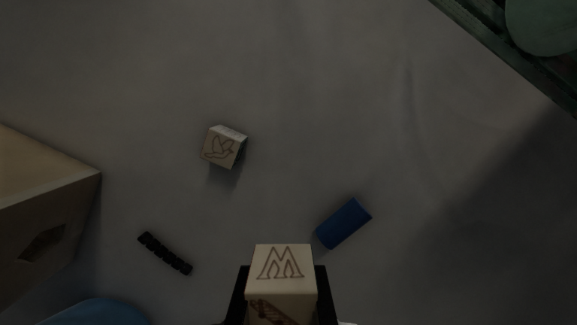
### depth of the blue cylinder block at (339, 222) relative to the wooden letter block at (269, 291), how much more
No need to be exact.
12cm

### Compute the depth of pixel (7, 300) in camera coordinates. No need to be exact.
19cm

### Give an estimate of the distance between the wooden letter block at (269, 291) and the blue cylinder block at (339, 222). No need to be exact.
14cm

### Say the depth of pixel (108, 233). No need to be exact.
24cm

